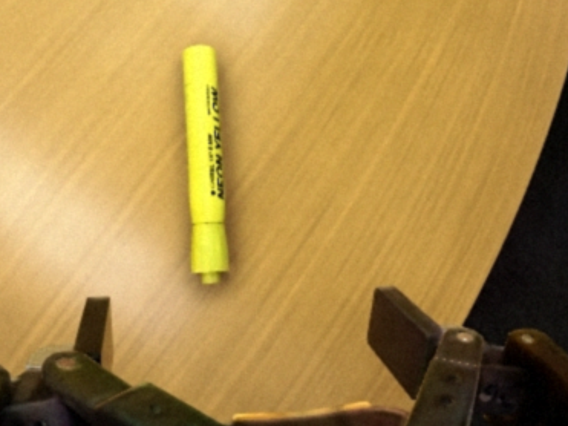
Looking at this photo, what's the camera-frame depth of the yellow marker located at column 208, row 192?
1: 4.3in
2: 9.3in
2
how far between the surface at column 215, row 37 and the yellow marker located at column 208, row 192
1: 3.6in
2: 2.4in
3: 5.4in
1
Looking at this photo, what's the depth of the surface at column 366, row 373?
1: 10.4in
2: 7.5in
1
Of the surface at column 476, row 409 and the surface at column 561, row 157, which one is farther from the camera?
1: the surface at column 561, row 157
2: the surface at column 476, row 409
1
